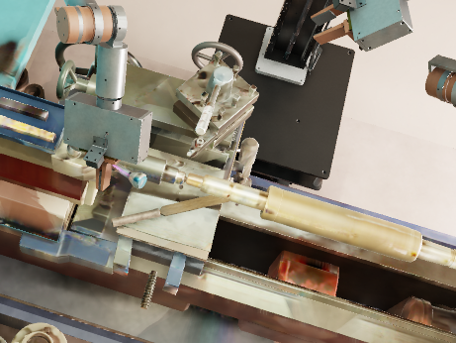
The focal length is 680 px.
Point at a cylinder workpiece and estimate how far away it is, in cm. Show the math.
Location: (357, 229)
Edges: (267, 202), (420, 249)
Apparent span = √((420 − 267)² + (249 − 202)²) = 160 px
True span ≈ 30.0 cm
Distance from the camera = focal length × true span ÷ apparent span = 680 × 30.0 ÷ 160 = 127.5 cm
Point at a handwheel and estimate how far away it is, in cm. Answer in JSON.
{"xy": [222, 47], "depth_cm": 165.8}
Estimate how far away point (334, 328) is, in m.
1.49
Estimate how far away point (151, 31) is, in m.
2.81
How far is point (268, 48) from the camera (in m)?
2.23
